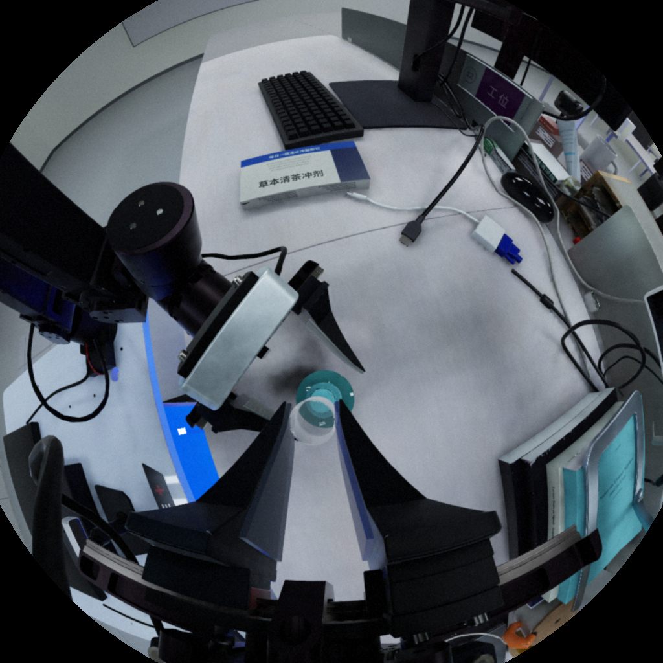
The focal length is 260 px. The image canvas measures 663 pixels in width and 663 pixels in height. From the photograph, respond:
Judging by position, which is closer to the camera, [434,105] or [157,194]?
[157,194]

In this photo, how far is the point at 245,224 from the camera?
32.1 centimetres

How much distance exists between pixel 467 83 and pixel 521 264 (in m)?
0.42

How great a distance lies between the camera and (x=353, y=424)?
0.299 ft

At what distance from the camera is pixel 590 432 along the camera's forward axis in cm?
18.8

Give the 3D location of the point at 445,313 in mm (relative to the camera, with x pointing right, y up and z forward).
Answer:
(136, 21, 285)

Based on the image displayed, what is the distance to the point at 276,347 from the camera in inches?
11.04

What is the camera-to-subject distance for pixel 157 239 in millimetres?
117

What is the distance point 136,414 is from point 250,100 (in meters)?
0.69

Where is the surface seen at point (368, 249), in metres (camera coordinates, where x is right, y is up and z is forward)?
(0.046, 0.101, 0.306)

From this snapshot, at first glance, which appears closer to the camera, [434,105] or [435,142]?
[435,142]

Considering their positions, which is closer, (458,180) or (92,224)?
(92,224)

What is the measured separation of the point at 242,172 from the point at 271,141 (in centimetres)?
11.4

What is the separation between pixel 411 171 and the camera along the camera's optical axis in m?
0.34

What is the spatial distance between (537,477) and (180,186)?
0.42 metres

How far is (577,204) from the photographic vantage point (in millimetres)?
277

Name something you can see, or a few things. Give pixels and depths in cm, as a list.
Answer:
- book (512, 496): 20.8 cm
- keyboard (316, 119): 34.9 cm
- clear cylinder (310, 419): 9.9 cm
- white box (269, 188): 30.9 cm

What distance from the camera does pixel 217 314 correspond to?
0.10 metres
